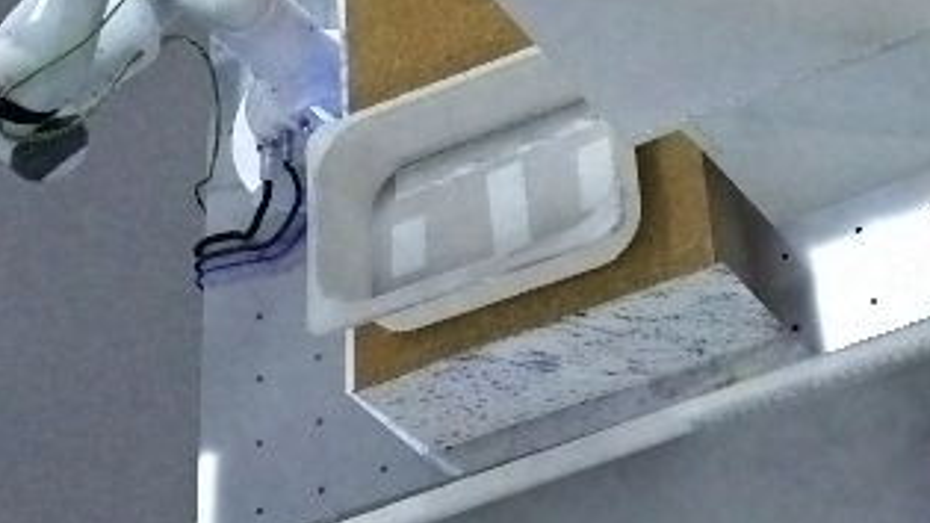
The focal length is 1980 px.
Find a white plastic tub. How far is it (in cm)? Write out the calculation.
Position in the image: (482, 231)
Endpoints: (418, 89), (492, 302)
Span in pixels = √((492 - 418)² + (302 - 89)²) = 225 px
Real span ≈ 28.2 cm
Depth = focal length × real span / span in pixels = 1980 × 28.2 / 225 = 248.2 cm
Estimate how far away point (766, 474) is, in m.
2.242
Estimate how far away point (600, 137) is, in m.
2.351
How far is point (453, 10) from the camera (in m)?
2.588
